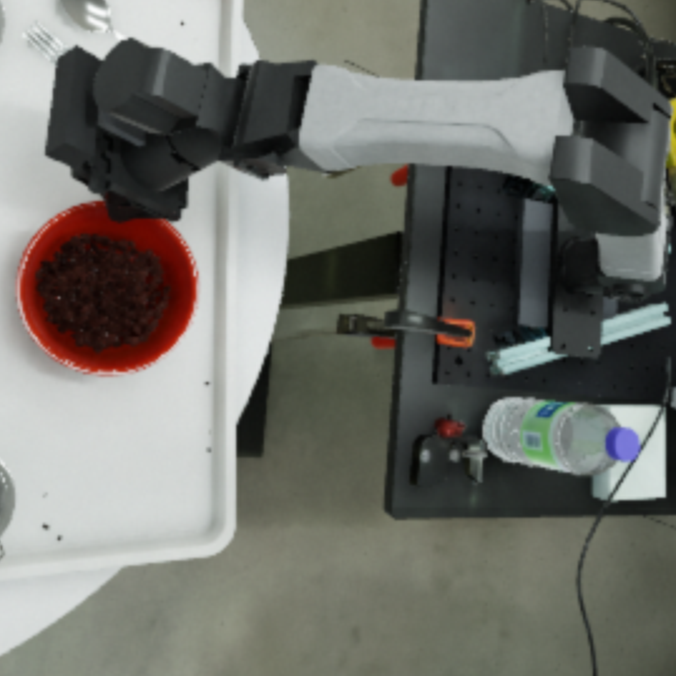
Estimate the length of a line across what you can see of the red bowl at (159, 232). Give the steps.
Real size ≈ 15.9 cm
Edges: (20, 266), (193, 316)
Size in pixels = √((193 - 20)² + (316 - 266)²) = 180 px
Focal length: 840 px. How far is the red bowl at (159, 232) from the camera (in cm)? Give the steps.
Distance = focal length × real size / size in pixels = 840 × 15.9 / 180 = 74.2 cm
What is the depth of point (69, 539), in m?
0.793
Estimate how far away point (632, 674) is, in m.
2.003
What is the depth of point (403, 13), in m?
1.876
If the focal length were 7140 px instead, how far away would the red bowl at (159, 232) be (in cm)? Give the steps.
Distance = focal length × real size / size in pixels = 7140 × 15.9 / 180 = 630.7 cm
